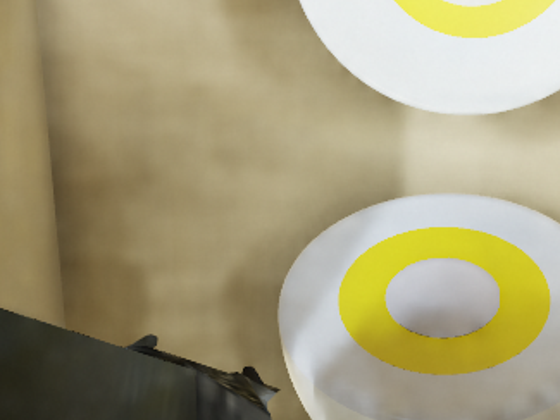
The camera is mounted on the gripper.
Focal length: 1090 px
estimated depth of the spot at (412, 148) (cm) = 14.4
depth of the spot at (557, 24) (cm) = 11.4
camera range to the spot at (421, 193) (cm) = 14.5
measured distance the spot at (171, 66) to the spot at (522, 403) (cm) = 6.3
